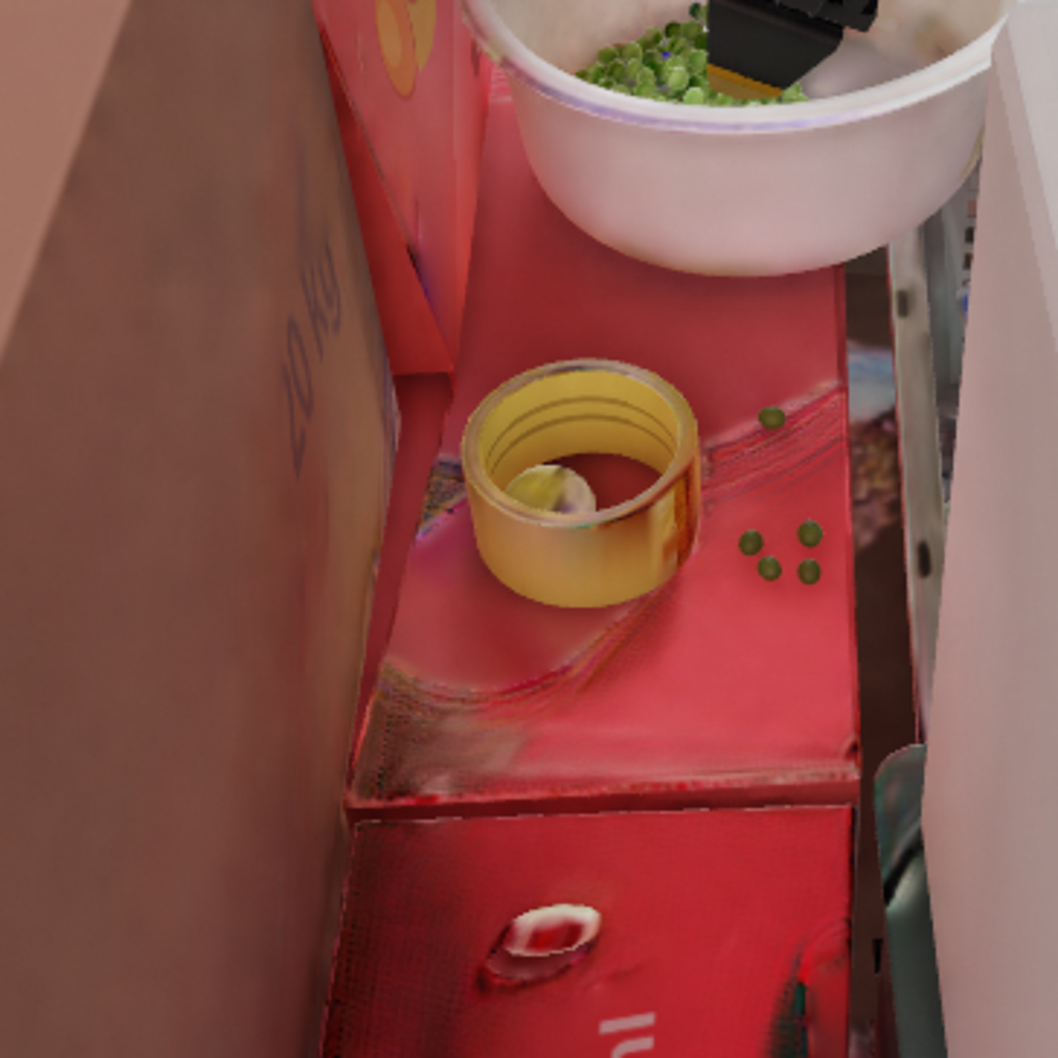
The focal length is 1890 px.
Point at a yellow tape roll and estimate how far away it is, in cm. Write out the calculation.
Pixel: (640, 550)
Opposite edges: (576, 361), (588, 607)
Size in pixels = sqrt((588 - 576)**2 + (607 - 361)**2) = 246 px
Physical size ~ 10.0 cm
Depth = focal length * physical size / size in pixels = 1890 * 10.0 / 246 = 76.8 cm
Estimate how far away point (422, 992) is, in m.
0.630
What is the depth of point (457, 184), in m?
0.855
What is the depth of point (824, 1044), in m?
0.599
